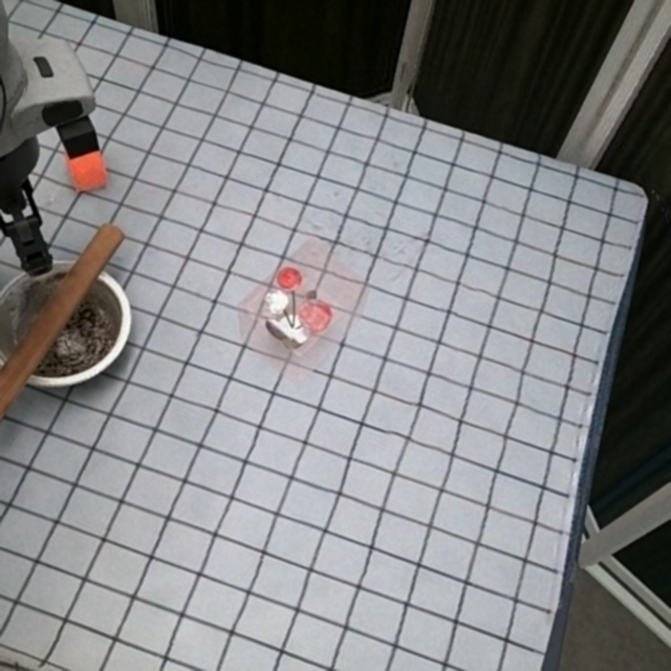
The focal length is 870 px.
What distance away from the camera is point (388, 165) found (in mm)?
1045

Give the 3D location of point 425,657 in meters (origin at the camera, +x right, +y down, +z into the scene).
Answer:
(0.083, 0.297, 0.806)

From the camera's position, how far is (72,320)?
918 mm

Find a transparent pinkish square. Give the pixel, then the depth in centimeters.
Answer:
(309, 290), 86.8 centimeters

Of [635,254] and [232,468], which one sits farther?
[635,254]

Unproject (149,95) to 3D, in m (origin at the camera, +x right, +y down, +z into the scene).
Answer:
(-0.225, -0.290, 1.059)

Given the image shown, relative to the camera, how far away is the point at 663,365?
46.47 inches

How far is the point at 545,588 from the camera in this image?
843 mm

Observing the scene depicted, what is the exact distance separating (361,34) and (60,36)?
736 millimetres

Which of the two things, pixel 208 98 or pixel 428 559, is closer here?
pixel 428 559

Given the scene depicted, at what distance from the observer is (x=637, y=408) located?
127.1cm

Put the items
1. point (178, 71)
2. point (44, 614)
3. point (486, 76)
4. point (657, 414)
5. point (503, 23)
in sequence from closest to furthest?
point (44, 614) → point (178, 71) → point (657, 414) → point (503, 23) → point (486, 76)

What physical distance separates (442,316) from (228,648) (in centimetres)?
41.0

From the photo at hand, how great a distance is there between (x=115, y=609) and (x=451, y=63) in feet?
3.89

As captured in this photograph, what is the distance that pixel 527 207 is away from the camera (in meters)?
1.04

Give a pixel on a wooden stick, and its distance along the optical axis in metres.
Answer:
[23, 367], 0.818 metres

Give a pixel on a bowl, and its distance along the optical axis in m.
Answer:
(118, 321), 0.901 m

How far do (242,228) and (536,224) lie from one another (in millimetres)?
342

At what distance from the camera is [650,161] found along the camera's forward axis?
1.10 metres

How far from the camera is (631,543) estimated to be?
139.5 centimetres
